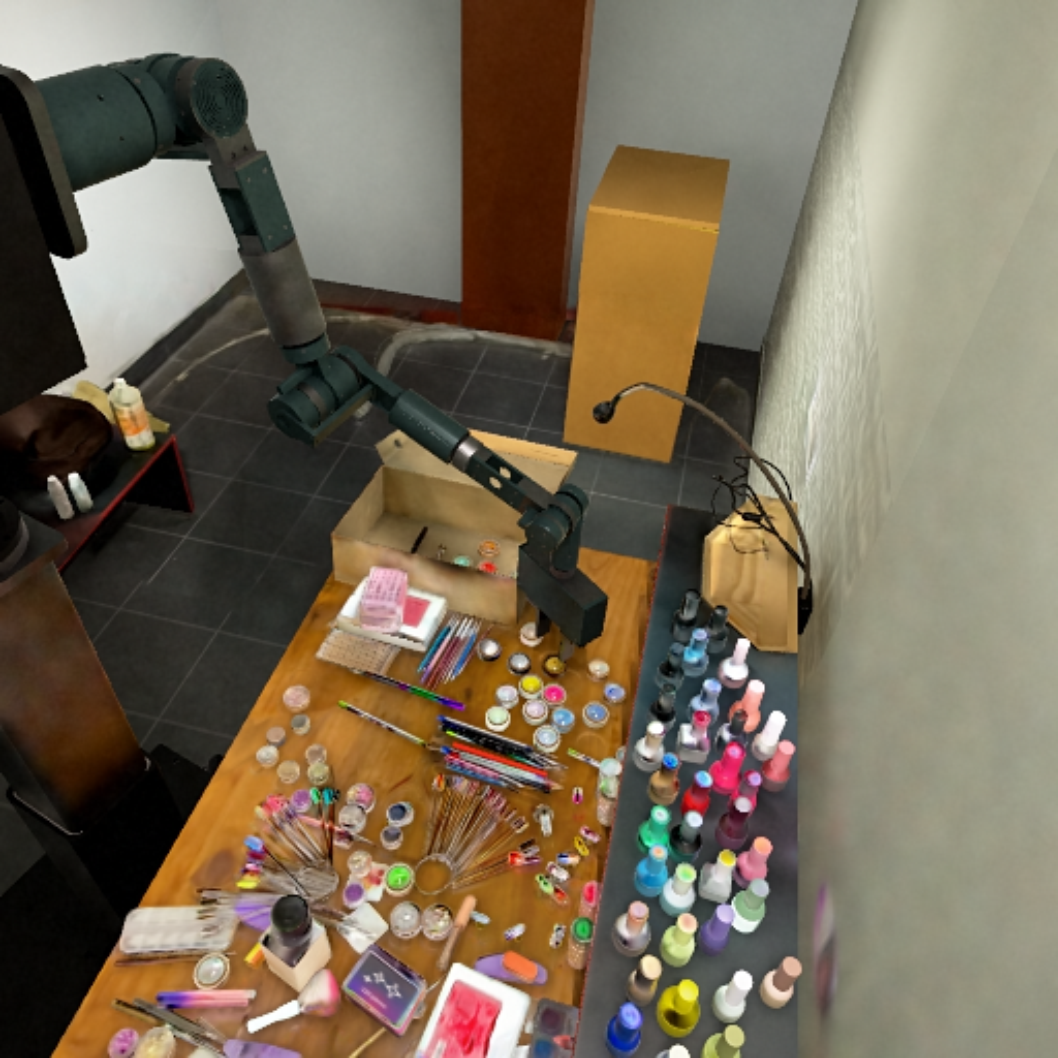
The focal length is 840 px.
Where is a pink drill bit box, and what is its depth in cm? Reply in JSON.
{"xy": [391, 598], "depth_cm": 133.0}
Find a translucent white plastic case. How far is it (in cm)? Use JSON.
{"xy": [184, 930], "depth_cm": 100.5}
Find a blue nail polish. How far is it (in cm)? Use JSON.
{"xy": [643, 877], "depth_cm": 89.9}
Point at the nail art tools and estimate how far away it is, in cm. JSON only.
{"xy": [308, 889], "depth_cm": 104.8}
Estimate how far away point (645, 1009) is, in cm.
83.3
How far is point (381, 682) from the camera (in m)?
1.298
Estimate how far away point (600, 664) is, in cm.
132.4
